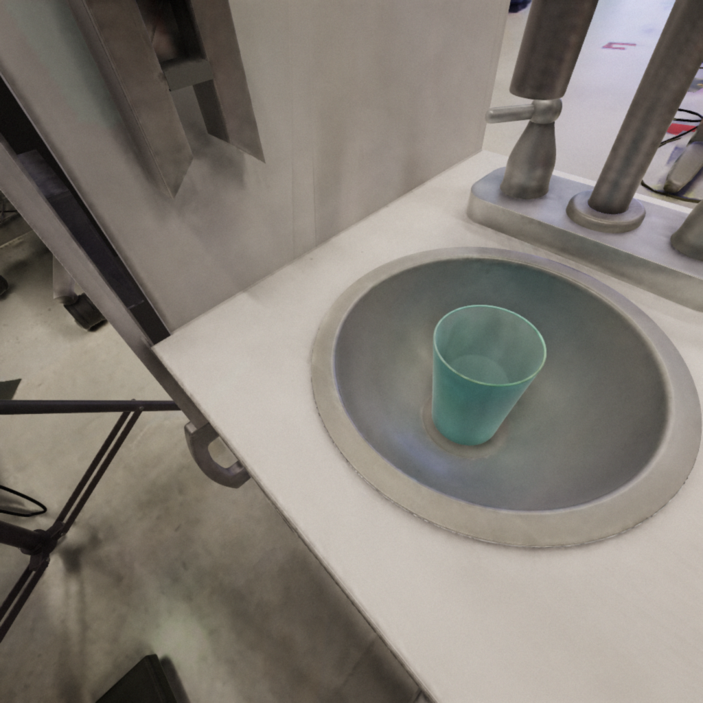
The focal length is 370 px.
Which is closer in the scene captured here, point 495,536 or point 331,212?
point 495,536

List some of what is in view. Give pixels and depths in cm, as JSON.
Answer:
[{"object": "grey faucet spout", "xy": [671, 47], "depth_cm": 15.1}, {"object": "teal cup", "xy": [487, 385], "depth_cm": 15.2}, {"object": "faucet handle", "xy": [534, 172], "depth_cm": 21.6}]

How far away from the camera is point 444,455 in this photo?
0.20m

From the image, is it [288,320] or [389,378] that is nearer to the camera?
[288,320]

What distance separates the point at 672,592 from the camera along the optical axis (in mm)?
110

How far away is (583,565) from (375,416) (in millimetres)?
110

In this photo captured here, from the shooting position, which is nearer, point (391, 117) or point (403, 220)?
point (391, 117)

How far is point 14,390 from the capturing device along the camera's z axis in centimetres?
77.0

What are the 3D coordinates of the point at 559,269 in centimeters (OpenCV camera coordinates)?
(11.5, -4.5, 20.2)

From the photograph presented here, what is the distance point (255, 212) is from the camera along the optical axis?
0.639ft

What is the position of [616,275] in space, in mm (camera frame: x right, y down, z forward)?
(143, -41, 198)

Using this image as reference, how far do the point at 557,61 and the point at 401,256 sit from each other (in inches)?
4.65

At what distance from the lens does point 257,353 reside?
184mm

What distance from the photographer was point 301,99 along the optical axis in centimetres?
17.9

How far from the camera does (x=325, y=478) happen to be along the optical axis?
14.0 centimetres

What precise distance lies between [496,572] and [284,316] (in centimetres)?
14.6

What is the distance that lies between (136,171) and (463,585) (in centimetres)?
19.2

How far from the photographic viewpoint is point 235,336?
0.19 m
